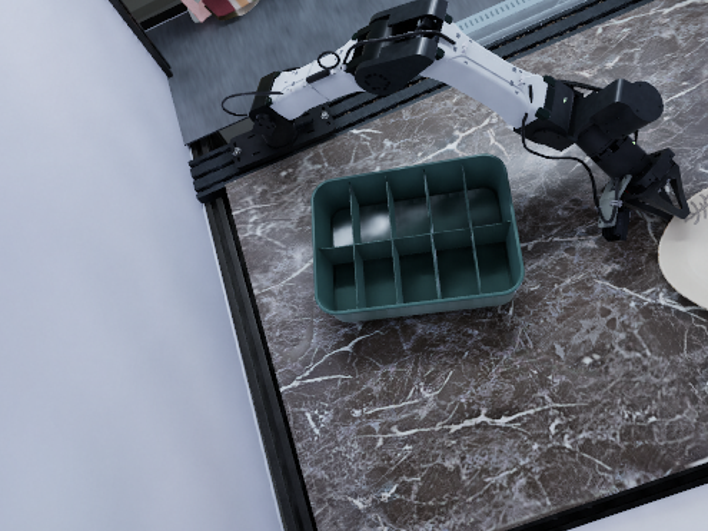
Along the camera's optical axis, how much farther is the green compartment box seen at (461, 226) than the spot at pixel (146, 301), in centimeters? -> The green compartment box seen at (461, 226) is 24.7 cm farther back.
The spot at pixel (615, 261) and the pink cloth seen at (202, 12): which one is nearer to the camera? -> The spot at pixel (615, 261) is the nearer one.
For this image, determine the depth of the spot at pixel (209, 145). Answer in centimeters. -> 124.5 cm.
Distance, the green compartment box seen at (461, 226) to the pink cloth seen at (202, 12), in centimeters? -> Roughly 73.7 cm in a straight line.
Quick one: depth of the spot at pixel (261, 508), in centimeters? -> 86.7 cm, roughly.
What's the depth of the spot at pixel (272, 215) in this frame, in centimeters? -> Approximately 108.6 cm.
